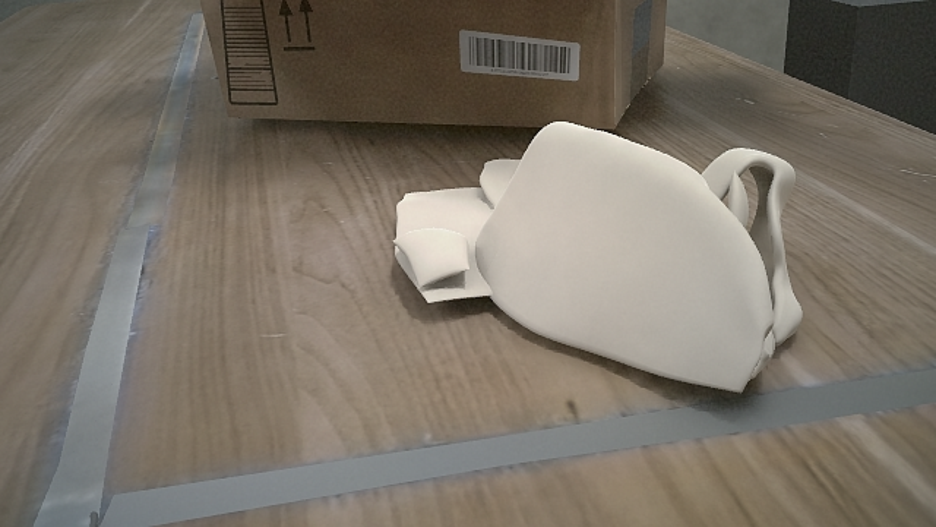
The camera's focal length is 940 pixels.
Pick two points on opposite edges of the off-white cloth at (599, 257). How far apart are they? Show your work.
True size: about 8.6 cm
Edges: (586, 351), (618, 136)
Apparent size = sqrt((618 - 586)^2 + (351 - 136)^2) = 217 px
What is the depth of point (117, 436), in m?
0.312
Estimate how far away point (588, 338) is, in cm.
33.9
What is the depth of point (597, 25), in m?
0.555
